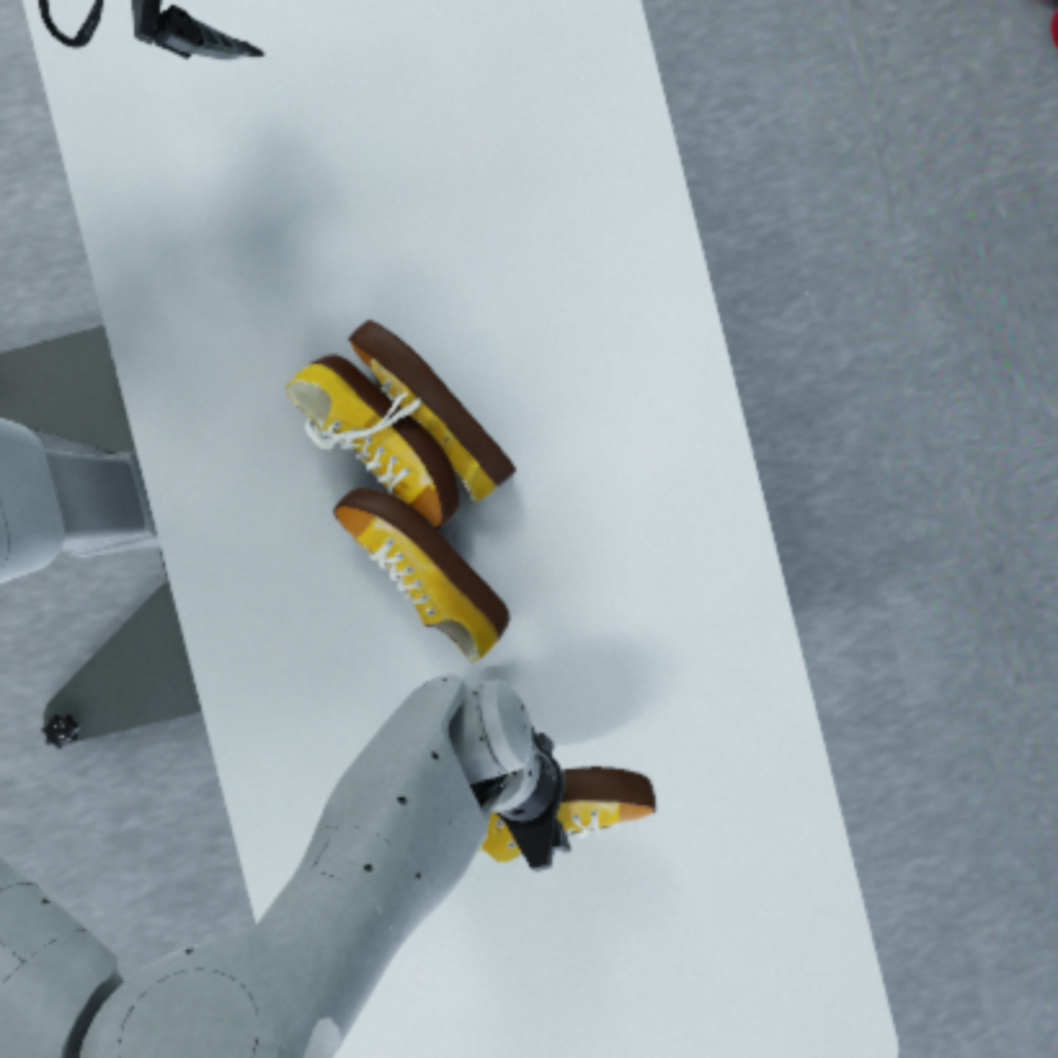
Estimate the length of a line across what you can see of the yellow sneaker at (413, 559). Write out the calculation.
Actual size ≈ 23.0 cm
Endpoints: (350, 490), (492, 644)
Size in the image = √((492 − 350)² + (644 − 490)²) = 209 px
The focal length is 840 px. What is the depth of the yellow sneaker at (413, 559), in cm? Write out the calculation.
Distance from the camera = focal length × actual size ÷ size in the image = 840 × 23.0 ÷ 209 = 92.4 cm
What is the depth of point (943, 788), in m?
1.789
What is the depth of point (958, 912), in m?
1.790
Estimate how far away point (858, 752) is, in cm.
178.0
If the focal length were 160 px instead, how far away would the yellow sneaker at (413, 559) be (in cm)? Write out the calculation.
Distance from the camera = focal length × actual size ÷ size in the image = 160 × 23.0 ÷ 209 = 17.6 cm
